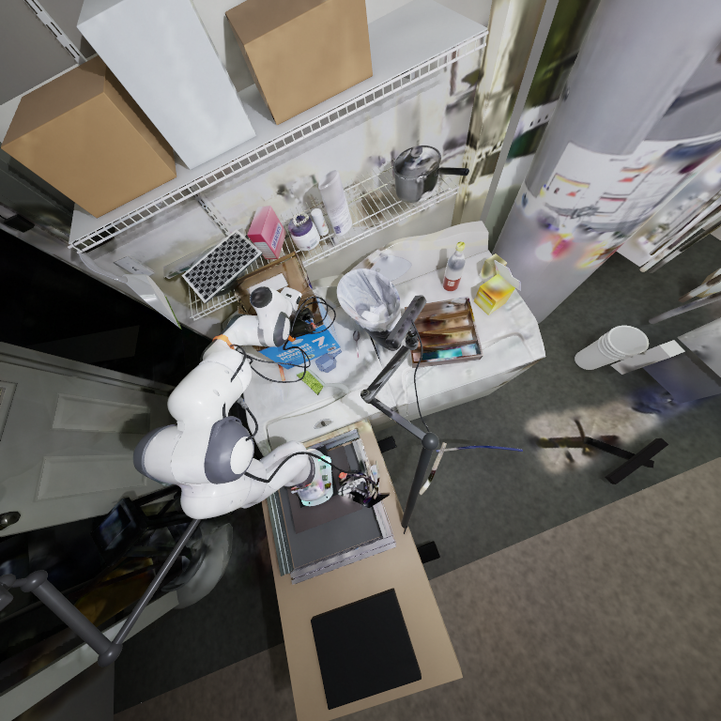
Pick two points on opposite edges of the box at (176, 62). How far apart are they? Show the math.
Physical size ≈ 20.3 cm
Edges: (133, 97), (209, 36)
Size in pixels = √((209 − 133)² + (97 − 36)²) = 97 px
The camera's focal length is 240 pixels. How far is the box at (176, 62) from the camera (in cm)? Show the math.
Depth = focal length × physical size ÷ size in pixels = 240 × 20.3 ÷ 97 = 50.2 cm
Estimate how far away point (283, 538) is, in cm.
99.3
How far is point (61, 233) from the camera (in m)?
0.809
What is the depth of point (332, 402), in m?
1.088
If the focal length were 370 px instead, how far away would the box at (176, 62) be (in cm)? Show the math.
Depth = focal length × physical size ÷ size in pixels = 370 × 20.3 ÷ 97 = 77.4 cm
